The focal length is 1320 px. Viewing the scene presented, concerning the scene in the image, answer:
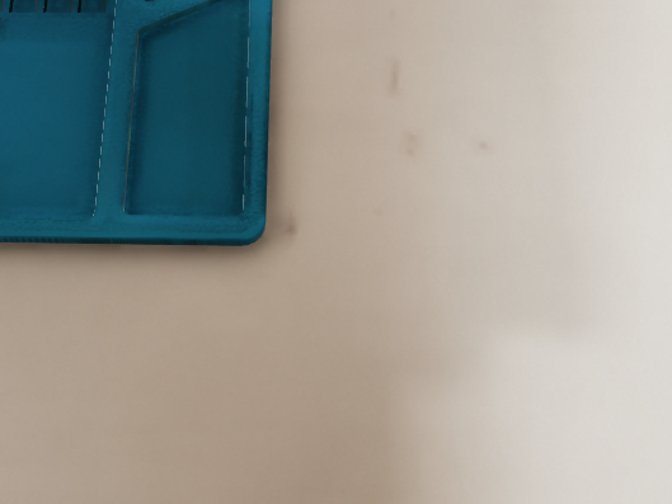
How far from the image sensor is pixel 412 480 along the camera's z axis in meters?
0.257

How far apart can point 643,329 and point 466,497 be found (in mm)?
52

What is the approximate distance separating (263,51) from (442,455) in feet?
0.331

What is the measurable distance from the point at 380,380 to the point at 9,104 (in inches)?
4.09

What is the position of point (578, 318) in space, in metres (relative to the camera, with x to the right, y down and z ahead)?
(0.050, 0.014, 0.274)

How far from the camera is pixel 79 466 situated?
0.839 feet

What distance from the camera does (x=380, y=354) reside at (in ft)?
0.882

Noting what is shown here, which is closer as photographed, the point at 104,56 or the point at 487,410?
the point at 487,410

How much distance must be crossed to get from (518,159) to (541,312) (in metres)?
0.037

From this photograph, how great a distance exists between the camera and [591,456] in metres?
0.260

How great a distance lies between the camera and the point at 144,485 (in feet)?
0.834

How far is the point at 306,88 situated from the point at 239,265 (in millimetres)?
47

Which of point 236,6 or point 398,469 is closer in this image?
point 398,469

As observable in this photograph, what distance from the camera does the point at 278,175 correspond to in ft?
0.944

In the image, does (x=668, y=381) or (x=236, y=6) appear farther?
(x=236, y=6)

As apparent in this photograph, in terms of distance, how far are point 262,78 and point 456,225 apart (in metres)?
0.055

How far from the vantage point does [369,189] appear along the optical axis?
287 millimetres

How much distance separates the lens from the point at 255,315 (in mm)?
272

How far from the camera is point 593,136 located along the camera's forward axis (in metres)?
0.295

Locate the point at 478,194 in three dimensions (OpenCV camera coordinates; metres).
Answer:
(0.031, -0.012, 0.287)

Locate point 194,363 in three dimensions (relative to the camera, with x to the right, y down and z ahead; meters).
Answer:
(-0.029, 0.023, 0.267)
